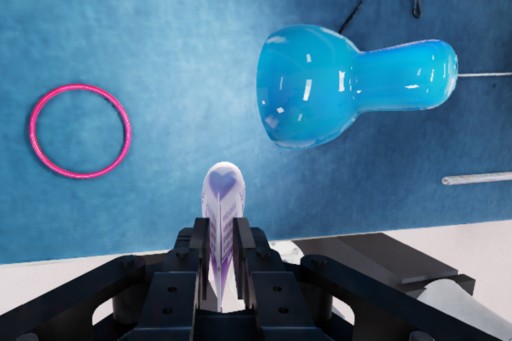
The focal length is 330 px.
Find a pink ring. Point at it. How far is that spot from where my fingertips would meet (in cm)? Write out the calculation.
Where the fingertips would meet: at (221, 242), depth: about 15.4 cm
Pink ring: at (127, 139), depth: about 42.4 cm
Ahead = object depth - fingertip depth = 42.4 - 15.4 = 27.0 cm
Right of the fingertips: about -12.3 cm
Down from the fingertips: about -8.5 cm
Total distance = sqrt(ahead^2 + right^2 + down^2) = sqrt(27.0^2 + (-12.3)^2 + (-8.5)^2) = 30.9 cm
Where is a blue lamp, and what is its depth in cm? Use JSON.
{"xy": [419, 75], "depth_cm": 21.6}
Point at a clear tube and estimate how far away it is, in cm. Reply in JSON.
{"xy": [468, 178], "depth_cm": 59.1}
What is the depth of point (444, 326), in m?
0.078
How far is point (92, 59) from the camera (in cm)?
39.8
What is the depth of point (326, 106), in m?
0.248
